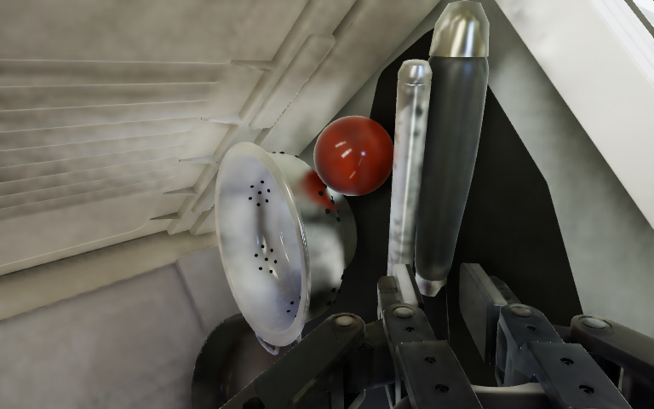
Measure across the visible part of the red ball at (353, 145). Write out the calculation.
Actual size: about 3.6 cm
Edges: (353, 115), (353, 195)
Apparent size = 195 - 115 = 80 px
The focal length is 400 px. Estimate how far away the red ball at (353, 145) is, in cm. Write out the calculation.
Distance from the camera = focal length * actual size / apparent size = 400 * 3.6 / 80 = 18.0 cm
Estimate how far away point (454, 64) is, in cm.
12.8
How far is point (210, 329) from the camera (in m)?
0.284
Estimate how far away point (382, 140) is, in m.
0.176
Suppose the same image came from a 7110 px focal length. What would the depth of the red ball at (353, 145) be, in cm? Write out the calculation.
Distance from the camera = focal length * actual size / apparent size = 7110 * 3.6 / 80 = 319.9 cm
